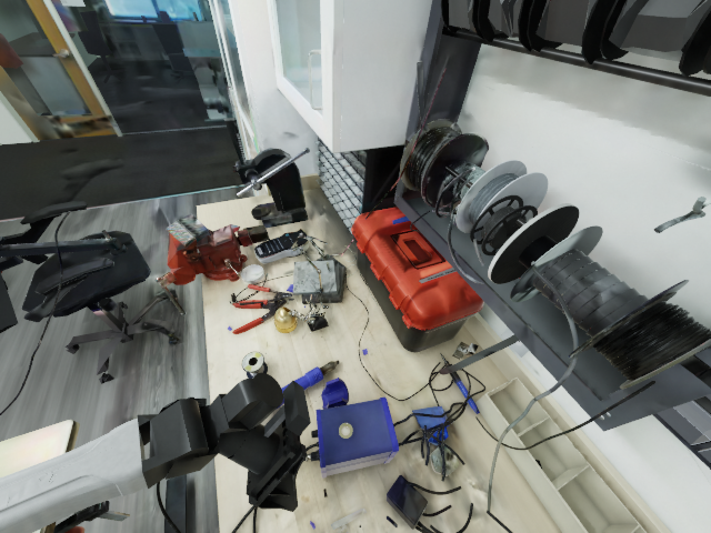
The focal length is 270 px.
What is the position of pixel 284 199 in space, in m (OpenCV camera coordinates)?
(-0.290, -0.276, 1.107)

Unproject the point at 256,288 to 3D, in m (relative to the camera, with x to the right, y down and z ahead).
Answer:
(-0.334, 0.073, 0.905)

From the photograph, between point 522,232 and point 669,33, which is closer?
point 669,33

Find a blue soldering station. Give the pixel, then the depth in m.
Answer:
(364, 448), 0.504 m

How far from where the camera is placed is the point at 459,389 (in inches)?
28.75

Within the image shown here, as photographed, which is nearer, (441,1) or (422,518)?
(441,1)

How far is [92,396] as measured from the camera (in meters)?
1.497

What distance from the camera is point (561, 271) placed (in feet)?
1.298

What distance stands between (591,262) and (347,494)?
626mm

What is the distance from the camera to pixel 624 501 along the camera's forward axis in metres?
0.545

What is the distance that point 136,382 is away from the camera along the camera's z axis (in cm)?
156.3

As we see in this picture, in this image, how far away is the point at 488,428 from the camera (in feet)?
2.192

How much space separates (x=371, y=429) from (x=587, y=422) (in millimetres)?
353

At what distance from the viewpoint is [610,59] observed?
33.4 cm

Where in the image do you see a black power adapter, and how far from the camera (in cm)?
(412, 500), 53.3 cm

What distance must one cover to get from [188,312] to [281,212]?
50.10 inches

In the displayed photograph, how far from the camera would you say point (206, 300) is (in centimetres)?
87.8

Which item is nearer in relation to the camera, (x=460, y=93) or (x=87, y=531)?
(x=460, y=93)

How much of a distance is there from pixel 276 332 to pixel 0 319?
4.231 ft
